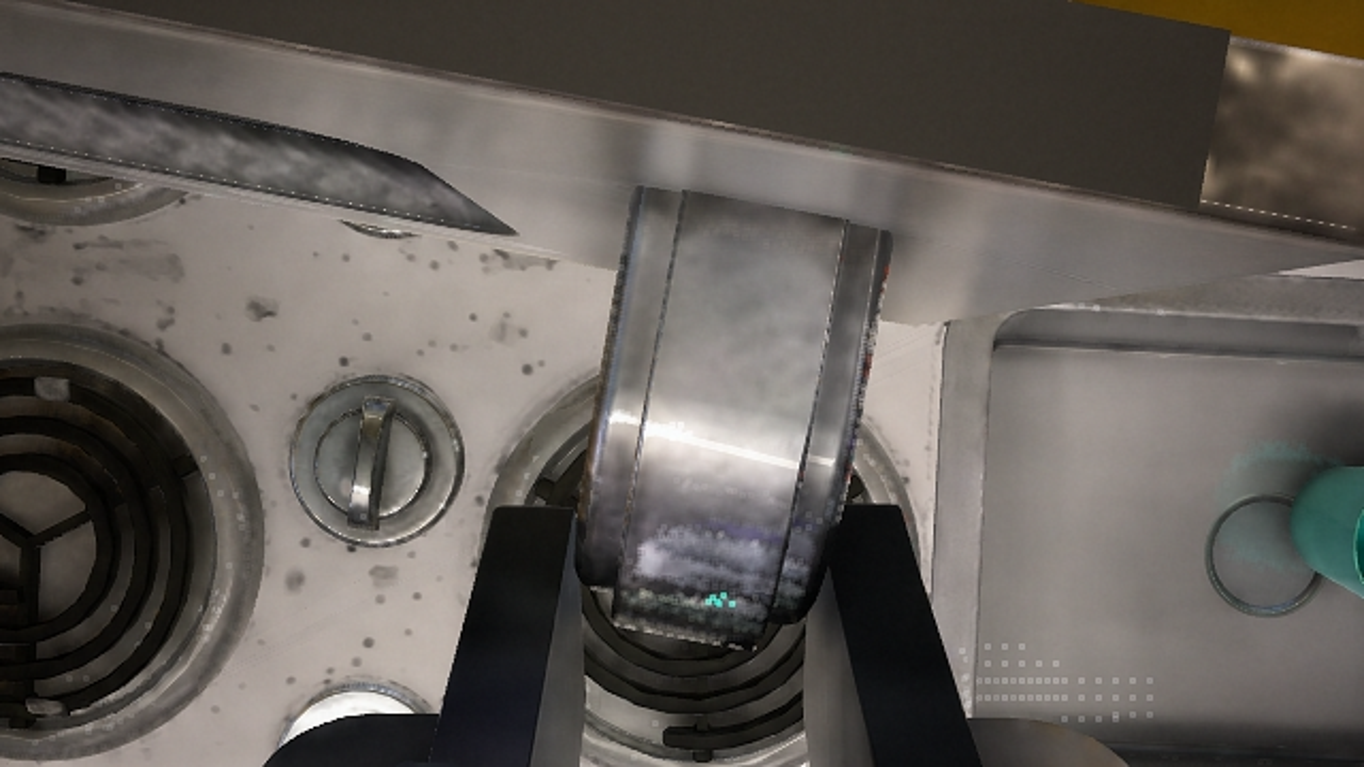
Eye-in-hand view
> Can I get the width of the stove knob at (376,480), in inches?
~1.4 inches
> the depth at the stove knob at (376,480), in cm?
~46.9 centimeters
